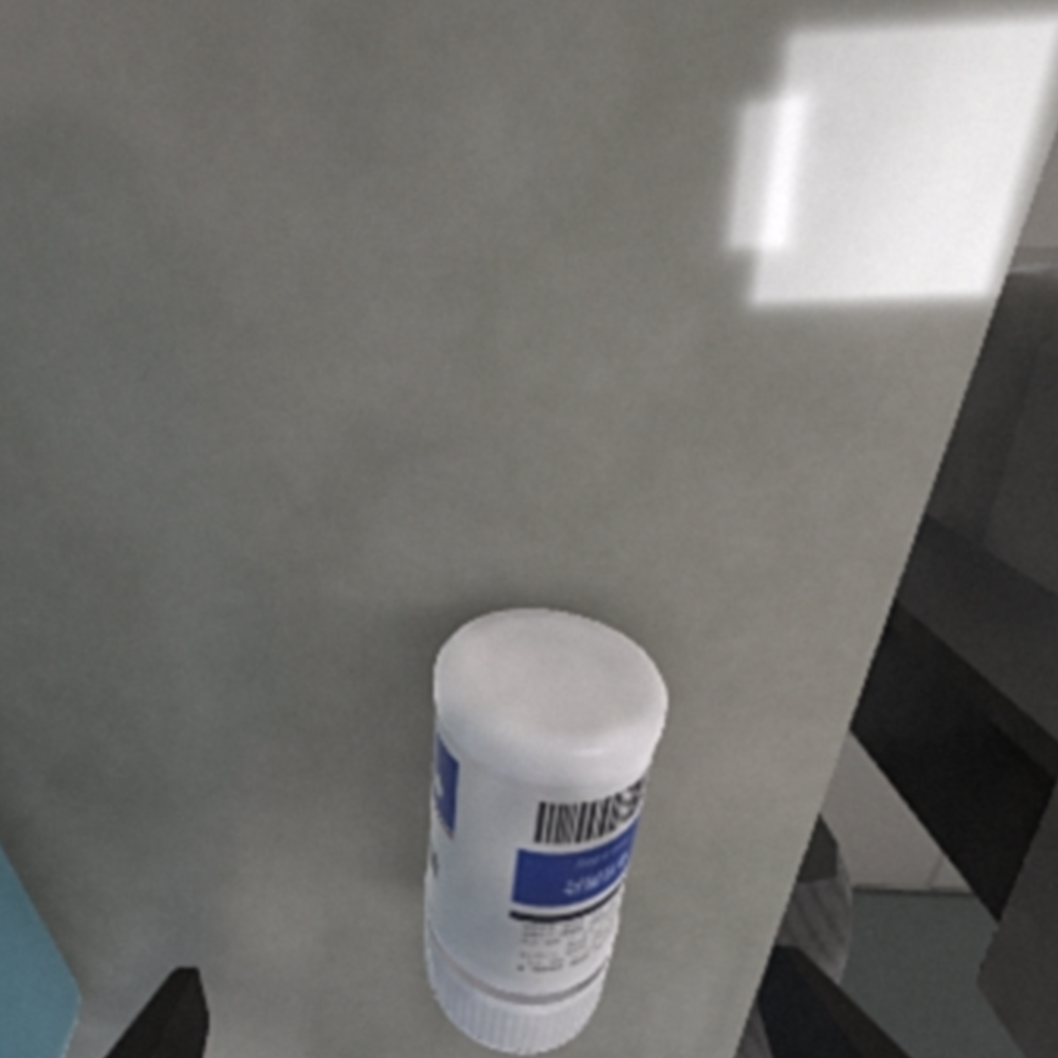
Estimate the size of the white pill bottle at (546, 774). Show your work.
Actual span ≈ 8.3 cm
Endpoints: (536, 1013), (554, 612)
Span in the image = sqrt((554 - 536)^2 + (1013 - 612)^2) = 401 px
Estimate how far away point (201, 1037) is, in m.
0.098
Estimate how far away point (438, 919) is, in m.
0.145
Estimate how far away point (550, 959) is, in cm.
13.2
